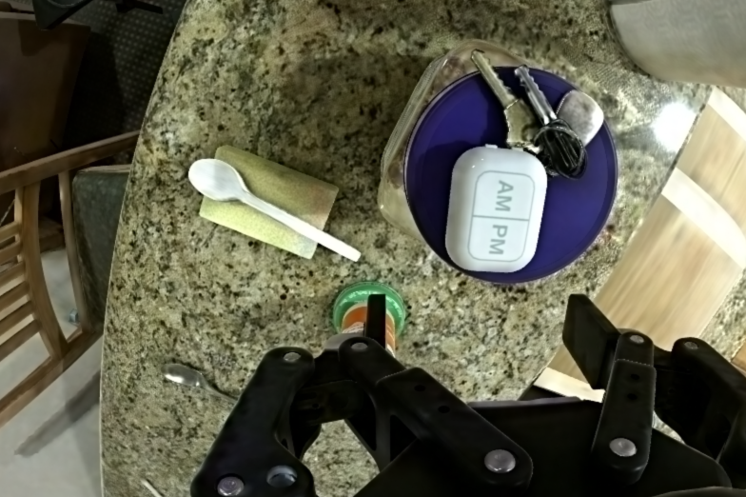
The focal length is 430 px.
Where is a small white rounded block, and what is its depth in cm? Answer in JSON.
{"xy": [492, 231], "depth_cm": 19.2}
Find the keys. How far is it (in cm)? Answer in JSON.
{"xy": [581, 118], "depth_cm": 18.8}
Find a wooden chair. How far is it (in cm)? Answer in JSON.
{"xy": [85, 210], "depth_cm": 72.4}
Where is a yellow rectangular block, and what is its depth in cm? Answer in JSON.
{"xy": [284, 193], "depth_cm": 36.0}
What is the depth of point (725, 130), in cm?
43.1
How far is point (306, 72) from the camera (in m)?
0.339
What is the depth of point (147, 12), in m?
1.102
